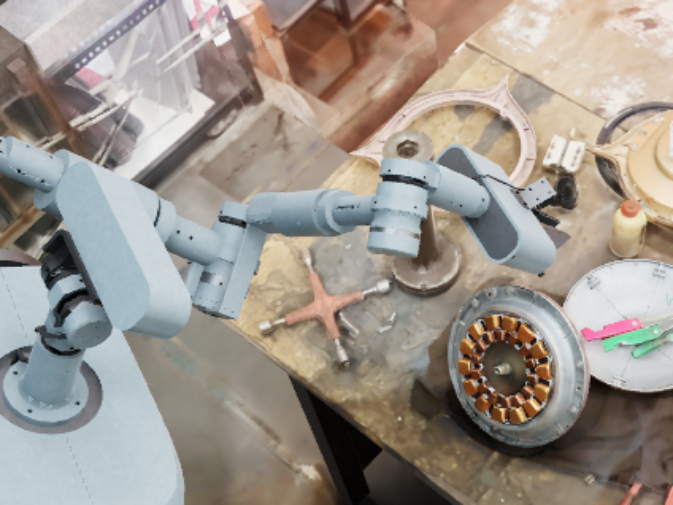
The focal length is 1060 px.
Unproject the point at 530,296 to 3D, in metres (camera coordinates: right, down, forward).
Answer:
(0.242, 0.054, 1.313)

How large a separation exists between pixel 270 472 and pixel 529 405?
112.1 centimetres

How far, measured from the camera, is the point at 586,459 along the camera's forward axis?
132.5 cm

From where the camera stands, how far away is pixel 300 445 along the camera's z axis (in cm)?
233.5

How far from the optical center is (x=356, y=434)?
6.760 ft

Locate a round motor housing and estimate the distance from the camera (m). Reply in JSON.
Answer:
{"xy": [511, 378], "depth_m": 1.321}

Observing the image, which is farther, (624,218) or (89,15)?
(89,15)

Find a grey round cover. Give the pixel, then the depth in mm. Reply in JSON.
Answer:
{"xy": [600, 308], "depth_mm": 1427}

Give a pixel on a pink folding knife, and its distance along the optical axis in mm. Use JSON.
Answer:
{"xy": [637, 323], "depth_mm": 1395}

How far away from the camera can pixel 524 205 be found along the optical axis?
118.8cm

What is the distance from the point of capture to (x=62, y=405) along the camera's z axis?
2.812 ft

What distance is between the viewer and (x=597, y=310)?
1.426m

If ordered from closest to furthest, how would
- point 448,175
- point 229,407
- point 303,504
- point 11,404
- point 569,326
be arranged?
point 11,404
point 448,175
point 569,326
point 303,504
point 229,407

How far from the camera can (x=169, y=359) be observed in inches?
98.65

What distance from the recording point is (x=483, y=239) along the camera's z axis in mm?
1145

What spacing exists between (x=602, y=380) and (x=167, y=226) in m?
0.579

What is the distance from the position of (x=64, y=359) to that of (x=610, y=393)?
2.605 feet

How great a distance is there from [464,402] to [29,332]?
26.52 inches

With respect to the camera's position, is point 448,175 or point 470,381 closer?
point 448,175

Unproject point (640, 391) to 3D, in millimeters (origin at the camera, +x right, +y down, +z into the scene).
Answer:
(382, 174, 1327)
